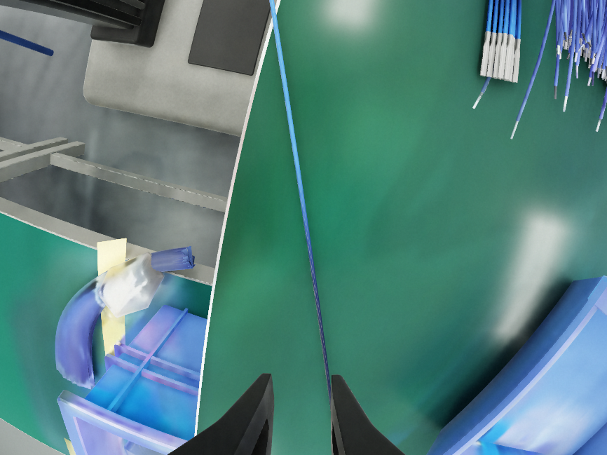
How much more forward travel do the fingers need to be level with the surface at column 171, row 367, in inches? Around 7.9 inches forward.
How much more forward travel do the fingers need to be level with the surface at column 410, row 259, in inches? Around 1.8 inches forward.
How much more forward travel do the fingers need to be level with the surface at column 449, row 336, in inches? Around 1.8 inches forward.
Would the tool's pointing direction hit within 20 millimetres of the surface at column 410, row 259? No
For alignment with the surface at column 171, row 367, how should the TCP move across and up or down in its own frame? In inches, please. Shift 6.3 inches left and 7.4 inches down.
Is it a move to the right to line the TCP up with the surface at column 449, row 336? Yes
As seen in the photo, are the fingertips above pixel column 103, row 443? Yes.
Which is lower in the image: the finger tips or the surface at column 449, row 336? The finger tips are lower in the image.
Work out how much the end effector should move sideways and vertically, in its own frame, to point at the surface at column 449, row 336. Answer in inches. Move the gripper 2.6 inches right and 0.7 inches down.
